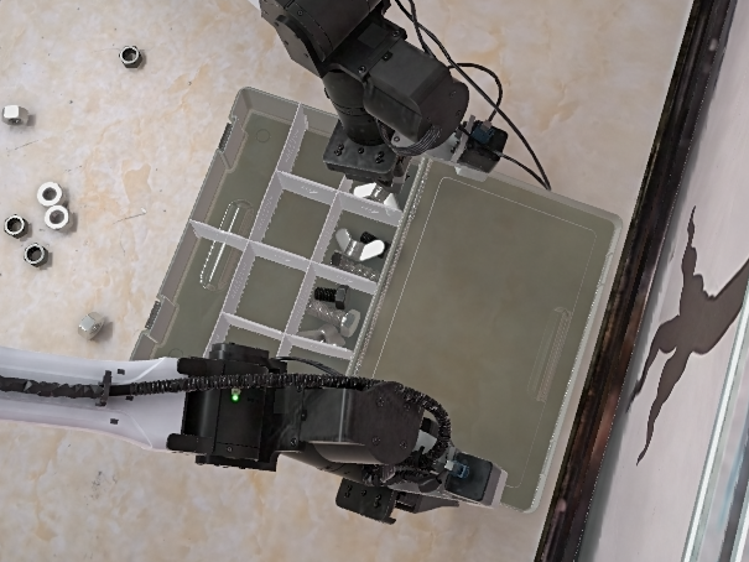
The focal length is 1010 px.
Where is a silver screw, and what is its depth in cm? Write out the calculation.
Position in the image: (344, 321)
Edges: (309, 303), (356, 326)
Size in pixels = sqrt((356 - 309)^2 + (326 - 303)^2) = 52 px
Real size: about 5.1 cm
Distance from the camera = focal length * real size / size in pixels = 1010 * 5.1 / 52 = 99.1 cm
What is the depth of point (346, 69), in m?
0.764
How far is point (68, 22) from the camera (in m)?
1.077
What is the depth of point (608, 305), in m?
0.995
